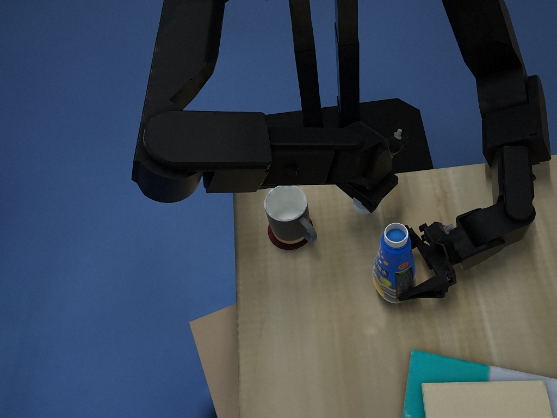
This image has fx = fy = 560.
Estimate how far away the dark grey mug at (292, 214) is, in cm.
105.2
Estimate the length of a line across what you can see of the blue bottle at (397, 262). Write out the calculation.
True size ≈ 6.8 cm
Edge pixels: (373, 264), (414, 261)
Size in the image = √((414 − 373)² + (264 − 261)²) = 41 px
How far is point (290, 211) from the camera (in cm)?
111.4
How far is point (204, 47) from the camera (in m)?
0.80
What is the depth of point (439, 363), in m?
0.94
